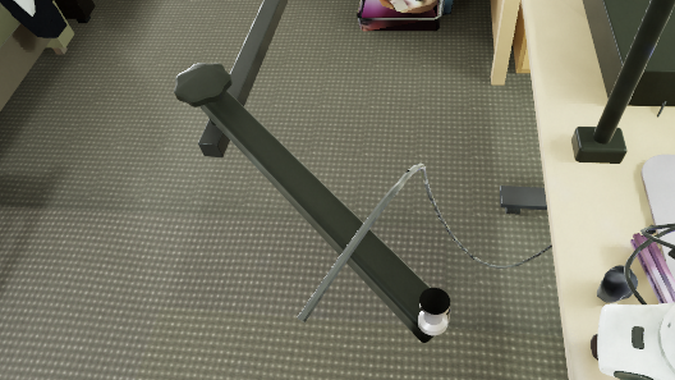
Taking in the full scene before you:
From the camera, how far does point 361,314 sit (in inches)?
63.50

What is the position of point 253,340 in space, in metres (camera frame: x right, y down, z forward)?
(-0.252, 0.455, 1.603)

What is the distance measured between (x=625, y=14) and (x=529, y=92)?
3.611 feet

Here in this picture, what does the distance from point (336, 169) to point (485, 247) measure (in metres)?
0.61

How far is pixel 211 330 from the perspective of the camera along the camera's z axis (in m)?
1.64

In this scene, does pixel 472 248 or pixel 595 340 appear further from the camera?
pixel 472 248

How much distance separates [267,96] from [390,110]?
1.755ft

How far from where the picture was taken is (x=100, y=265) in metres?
1.83

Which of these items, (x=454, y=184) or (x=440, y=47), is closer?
(x=454, y=184)

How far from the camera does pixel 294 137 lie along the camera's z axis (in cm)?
207.8

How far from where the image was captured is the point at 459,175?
187.6 cm

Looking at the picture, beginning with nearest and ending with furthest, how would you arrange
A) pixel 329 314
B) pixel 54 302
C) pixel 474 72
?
pixel 329 314 → pixel 54 302 → pixel 474 72

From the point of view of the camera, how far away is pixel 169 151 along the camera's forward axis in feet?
6.92

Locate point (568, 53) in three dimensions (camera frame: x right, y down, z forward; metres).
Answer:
(0.487, -0.289, 1.082)

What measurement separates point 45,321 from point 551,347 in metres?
1.57

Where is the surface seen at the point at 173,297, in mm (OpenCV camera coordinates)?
(-531, 347, 1722)

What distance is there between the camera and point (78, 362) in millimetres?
1630

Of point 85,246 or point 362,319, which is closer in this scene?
point 362,319

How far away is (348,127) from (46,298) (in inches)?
47.90

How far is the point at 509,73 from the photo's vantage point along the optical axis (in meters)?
2.15

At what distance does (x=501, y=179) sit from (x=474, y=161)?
0.12m

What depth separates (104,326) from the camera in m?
1.69

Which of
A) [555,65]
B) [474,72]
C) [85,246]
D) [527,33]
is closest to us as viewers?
[555,65]
